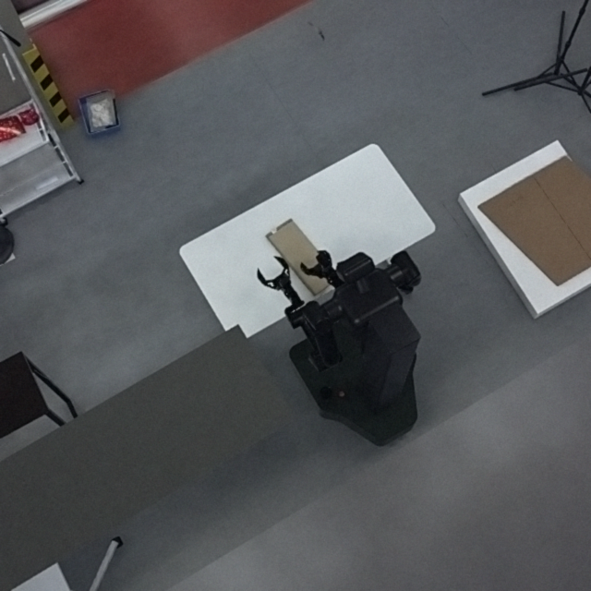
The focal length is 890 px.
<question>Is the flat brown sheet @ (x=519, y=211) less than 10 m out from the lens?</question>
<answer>yes</answer>
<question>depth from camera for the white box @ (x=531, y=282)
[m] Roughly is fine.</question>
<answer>It's about 5.2 m away.</answer>
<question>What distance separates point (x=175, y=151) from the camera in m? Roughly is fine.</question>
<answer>The depth is 5.6 m.</answer>
